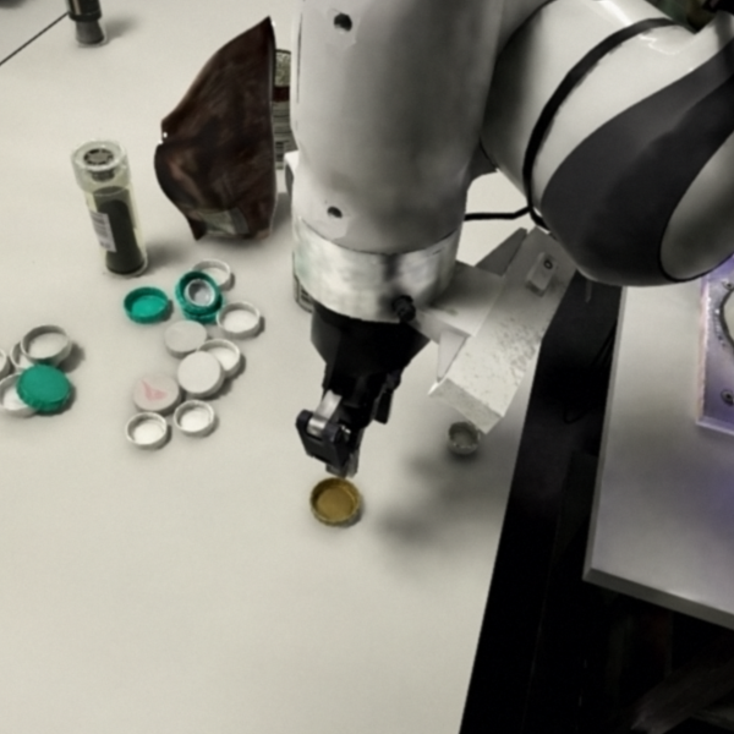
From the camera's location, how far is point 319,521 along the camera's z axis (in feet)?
1.914

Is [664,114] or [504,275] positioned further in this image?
[504,275]

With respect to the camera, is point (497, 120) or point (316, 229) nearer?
point (497, 120)

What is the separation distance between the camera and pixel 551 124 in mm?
298

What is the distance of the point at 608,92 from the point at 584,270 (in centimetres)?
7.3

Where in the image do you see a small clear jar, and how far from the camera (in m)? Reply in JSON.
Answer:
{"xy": [109, 217], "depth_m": 0.677}

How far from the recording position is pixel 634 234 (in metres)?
0.281

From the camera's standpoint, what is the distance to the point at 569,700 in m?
1.124

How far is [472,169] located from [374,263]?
0.230 ft

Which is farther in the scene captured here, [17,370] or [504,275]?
[17,370]

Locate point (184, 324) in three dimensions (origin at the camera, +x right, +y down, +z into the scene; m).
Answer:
(-0.171, -0.040, 0.691)

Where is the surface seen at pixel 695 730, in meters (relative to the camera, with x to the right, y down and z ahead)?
(0.469, 0.519, 1.040)

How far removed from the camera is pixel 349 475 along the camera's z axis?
20.53 inches

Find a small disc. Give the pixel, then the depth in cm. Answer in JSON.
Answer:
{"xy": [332, 511], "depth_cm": 59.2}

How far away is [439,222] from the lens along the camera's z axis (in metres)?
0.345

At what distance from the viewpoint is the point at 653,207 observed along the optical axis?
27.2cm

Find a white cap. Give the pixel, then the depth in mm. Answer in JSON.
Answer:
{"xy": [40, 348], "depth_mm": 657}

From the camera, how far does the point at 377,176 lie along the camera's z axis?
0.311 m

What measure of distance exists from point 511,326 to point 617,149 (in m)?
0.129

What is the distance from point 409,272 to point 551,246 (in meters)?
0.114

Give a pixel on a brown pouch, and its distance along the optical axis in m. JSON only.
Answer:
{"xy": [214, 114], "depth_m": 0.666}
